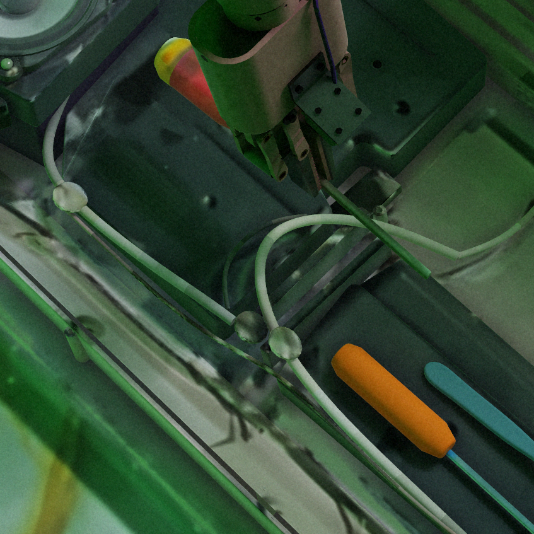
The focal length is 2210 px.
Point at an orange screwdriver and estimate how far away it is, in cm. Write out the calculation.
Location: (430, 433)
Opposite edges: (430, 454), (450, 430)
Apparent span = √((450 - 430)² + (454 - 430)²) = 31 px
Physical span ≈ 1.9 cm
Distance from the camera = focal length × physical span / apparent span = 2210 × 1.9 / 31 = 135.5 cm
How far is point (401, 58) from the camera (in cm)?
146.7
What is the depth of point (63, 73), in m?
1.398
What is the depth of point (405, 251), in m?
1.335
